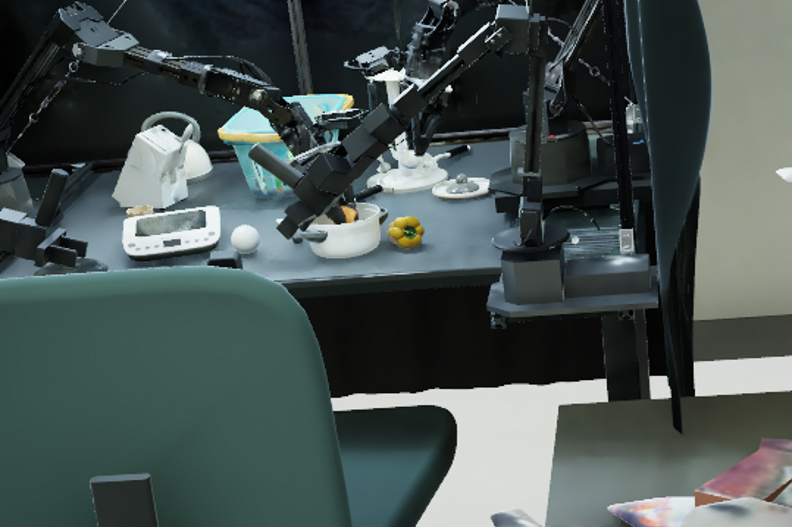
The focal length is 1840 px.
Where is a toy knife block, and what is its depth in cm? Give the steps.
Pixel: (143, 166)
Edge pixels: (126, 160), (186, 183)
Apparent span = √((186 - 126)² + (183 - 160)²) = 64 px
Real span ≈ 11.2 cm
Distance from the camera = focal length × real span / apparent span = 1840 × 11.2 / 64 = 322.0 cm
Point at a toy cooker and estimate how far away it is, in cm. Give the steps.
Pixel: (188, 237)
Edge pixels: (121, 241), (220, 228)
Apparent span = √((220 - 121)² + (241 - 228)²) = 100 px
Real span ≈ 15.4 cm
Distance from the camera = focal length × real span / apparent span = 1840 × 15.4 / 100 = 283.4 cm
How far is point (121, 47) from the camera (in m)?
2.847
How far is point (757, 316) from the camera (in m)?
4.263
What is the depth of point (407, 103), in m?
2.384
